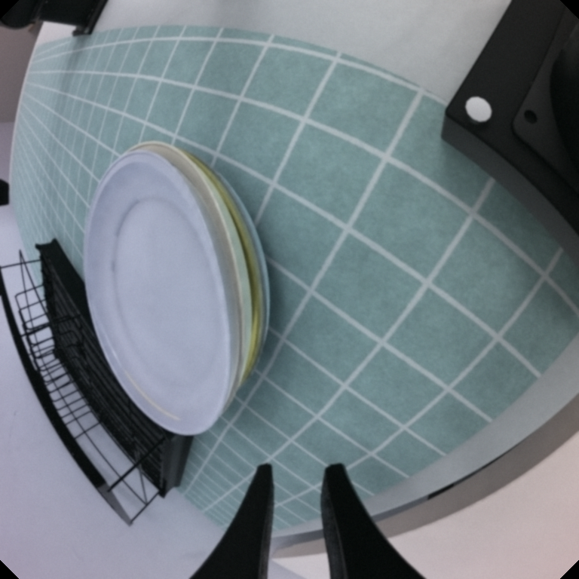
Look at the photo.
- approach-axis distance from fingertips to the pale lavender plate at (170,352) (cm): 9.0
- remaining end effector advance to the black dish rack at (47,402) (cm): 6.5
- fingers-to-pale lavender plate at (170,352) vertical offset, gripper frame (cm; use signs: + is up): +0.4
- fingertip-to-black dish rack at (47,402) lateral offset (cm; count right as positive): -22.9
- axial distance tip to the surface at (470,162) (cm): 4.5
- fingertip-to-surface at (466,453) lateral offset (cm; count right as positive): +11.1
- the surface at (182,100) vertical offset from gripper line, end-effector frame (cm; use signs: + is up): +18.2
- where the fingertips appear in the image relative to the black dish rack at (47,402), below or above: below
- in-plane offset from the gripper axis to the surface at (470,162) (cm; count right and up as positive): +7.7, +12.4
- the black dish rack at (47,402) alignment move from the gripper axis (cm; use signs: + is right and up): -22.9, -5.3
